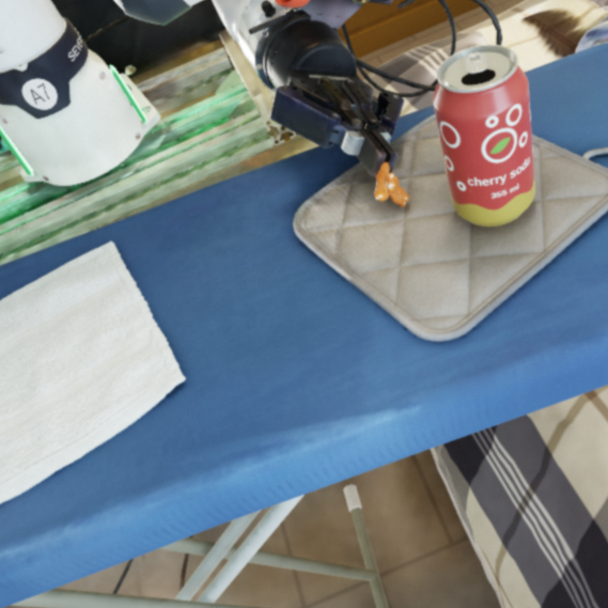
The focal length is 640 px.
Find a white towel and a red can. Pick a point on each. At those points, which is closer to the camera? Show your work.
White towel: pixel (74, 344), depth ≈ 54.1 cm
Red can: pixel (487, 135), depth ≈ 42.7 cm
Comparison: 42.7 < 54.1
Answer: red can
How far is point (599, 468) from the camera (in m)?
0.595
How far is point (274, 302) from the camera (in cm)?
52.0
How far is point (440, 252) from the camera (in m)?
0.497
